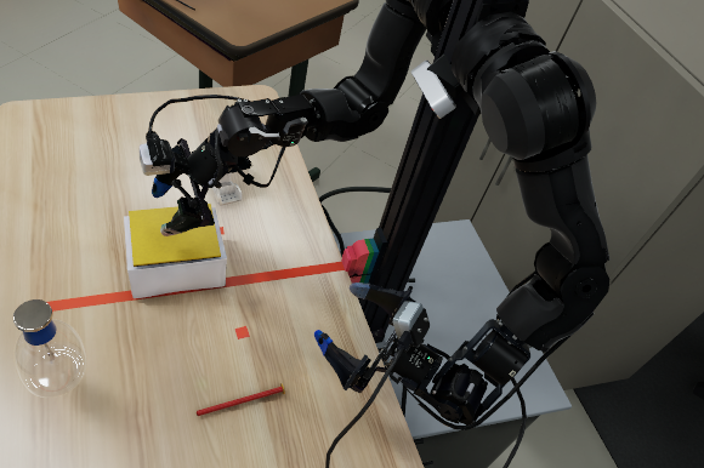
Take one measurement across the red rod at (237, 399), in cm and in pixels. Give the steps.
True size ≈ 13.0 cm
Opposite edges: (197, 410), (283, 388)
Size in pixels = √((283 - 197)² + (410 - 388)²) = 89 px
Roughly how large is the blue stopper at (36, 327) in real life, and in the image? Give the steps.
True size ≈ 6.1 cm
Opposite edges: (27, 300), (42, 344)
Size in pixels = √((42 - 27)² + (344 - 300)²) = 46 px
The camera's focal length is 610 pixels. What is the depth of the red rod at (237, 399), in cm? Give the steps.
Distance from the camera = focal length · true size / size in pixels = 610 · 13.0 / 89 = 89.1 cm
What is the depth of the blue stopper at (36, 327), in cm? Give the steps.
Distance from the camera = focal length · true size / size in pixels = 610 · 6.1 / 46 = 80.9 cm
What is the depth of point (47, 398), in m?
0.876
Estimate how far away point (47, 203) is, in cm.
111.5
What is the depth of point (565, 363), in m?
1.607
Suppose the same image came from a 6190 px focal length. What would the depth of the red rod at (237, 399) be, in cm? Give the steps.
Distance from the camera = focal length · true size / size in pixels = 6190 · 13.0 / 89 = 904.2 cm
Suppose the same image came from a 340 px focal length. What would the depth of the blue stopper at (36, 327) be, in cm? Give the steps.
Distance from the camera = focal length · true size / size in pixels = 340 · 6.1 / 46 = 45.1 cm
